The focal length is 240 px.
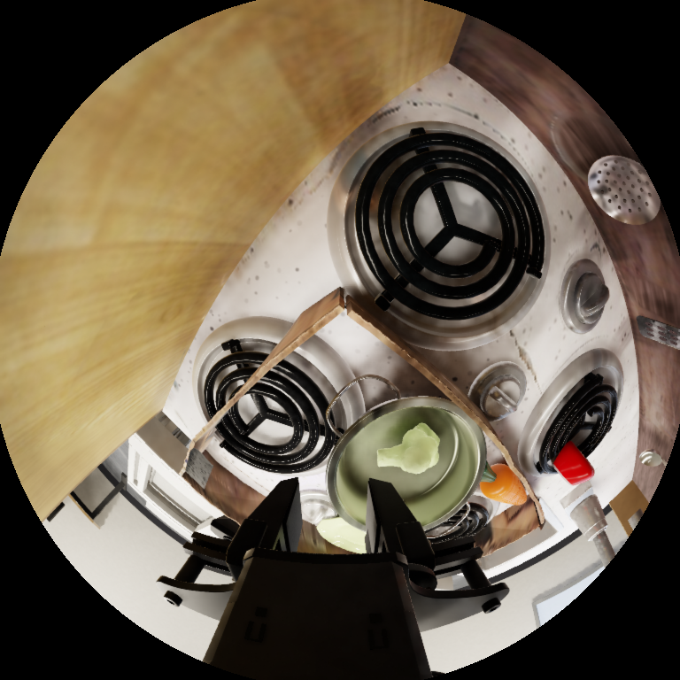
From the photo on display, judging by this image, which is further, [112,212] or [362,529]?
[362,529]

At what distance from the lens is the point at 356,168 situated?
95 mm

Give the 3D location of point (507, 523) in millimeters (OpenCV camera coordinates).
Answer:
(175, 191, 155)

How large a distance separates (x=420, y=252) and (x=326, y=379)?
0.281 ft

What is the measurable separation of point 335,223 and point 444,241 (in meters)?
0.053

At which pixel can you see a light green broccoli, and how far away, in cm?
[427, 455], 11.0 cm

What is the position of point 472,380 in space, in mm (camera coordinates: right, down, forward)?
(82, 25, 132)

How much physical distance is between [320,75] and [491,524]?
358 millimetres

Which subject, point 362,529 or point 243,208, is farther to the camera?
point 362,529

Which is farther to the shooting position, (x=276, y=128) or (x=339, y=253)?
(x=339, y=253)

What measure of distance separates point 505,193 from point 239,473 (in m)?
0.288

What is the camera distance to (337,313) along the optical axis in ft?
0.291

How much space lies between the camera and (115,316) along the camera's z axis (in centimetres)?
6.2

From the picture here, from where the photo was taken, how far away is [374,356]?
13.6cm

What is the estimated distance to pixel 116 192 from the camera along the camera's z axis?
32mm

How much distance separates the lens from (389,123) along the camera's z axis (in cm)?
9.2

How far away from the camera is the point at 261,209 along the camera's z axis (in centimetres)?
10.3

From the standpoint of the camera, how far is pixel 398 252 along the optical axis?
3.90 inches
